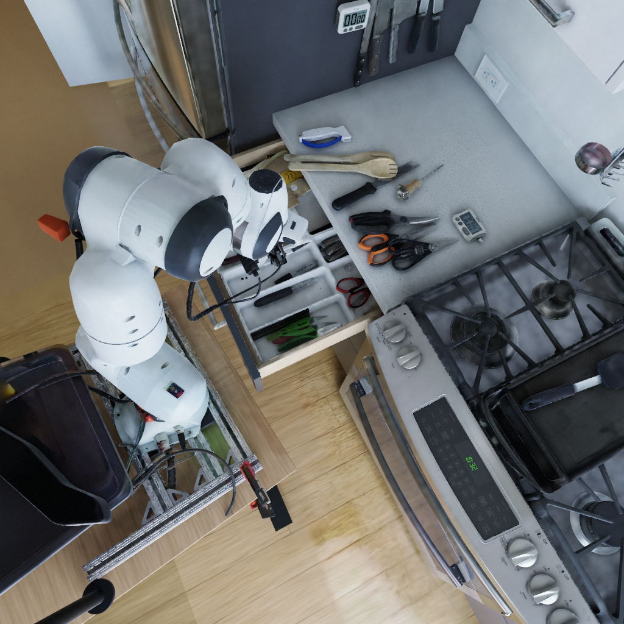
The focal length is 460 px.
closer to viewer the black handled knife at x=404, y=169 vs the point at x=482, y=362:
The point at x=482, y=362.
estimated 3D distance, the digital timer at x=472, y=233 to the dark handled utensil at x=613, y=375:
46.4 centimetres.
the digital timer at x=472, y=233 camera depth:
119.8 centimetres.
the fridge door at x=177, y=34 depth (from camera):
101.5 centimetres.
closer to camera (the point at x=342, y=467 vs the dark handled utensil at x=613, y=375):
The dark handled utensil at x=613, y=375.
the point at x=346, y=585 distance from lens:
169.7 centimetres.
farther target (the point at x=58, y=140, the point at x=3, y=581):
The point at x=58, y=140.
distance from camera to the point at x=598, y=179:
117.5 centimetres.
